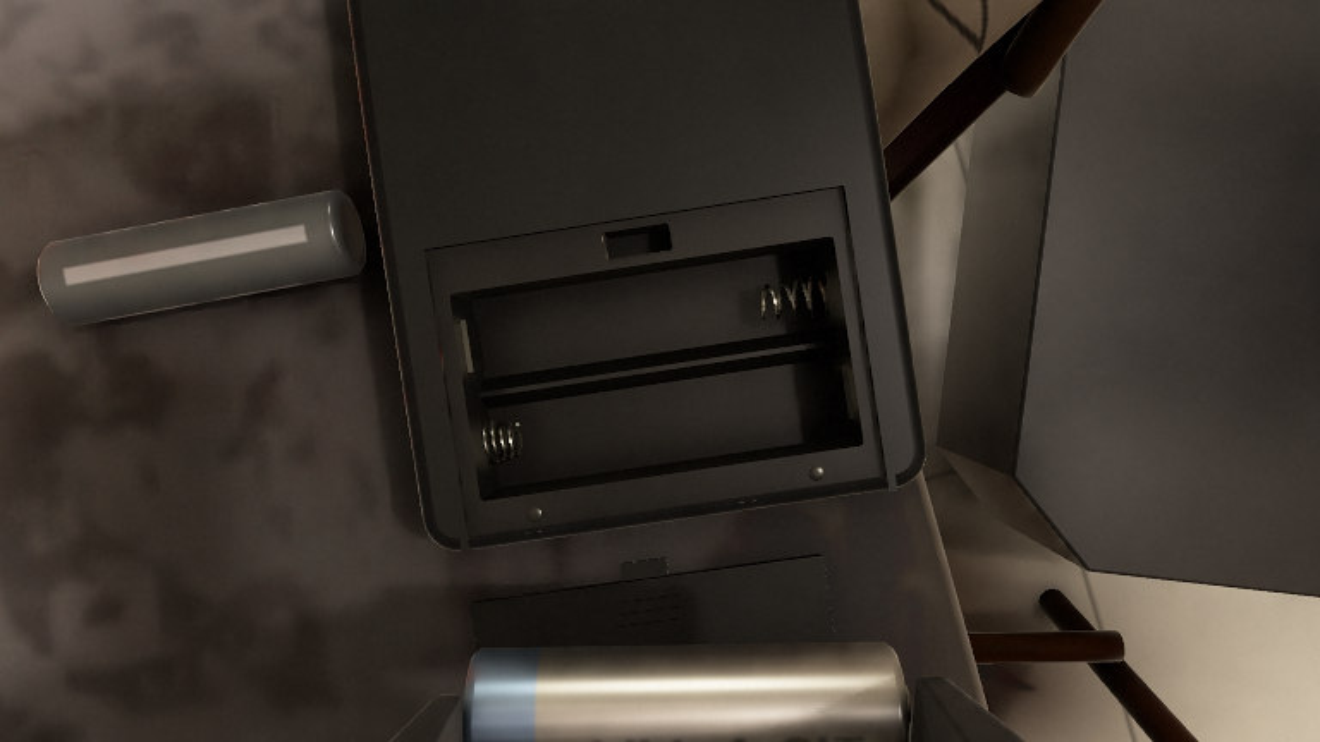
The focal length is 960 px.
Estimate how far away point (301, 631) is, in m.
0.167
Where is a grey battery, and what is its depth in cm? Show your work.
Position in the image: (260, 253)
Edges: (39, 288), (362, 229)
Span in the image = √((362 − 39)² + (288 − 229)²) = 328 px
Physical span ≈ 5.1 cm
Depth = focal length × physical span / span in the image = 960 × 5.1 / 328 = 14.9 cm
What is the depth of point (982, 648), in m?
0.779
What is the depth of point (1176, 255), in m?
0.676
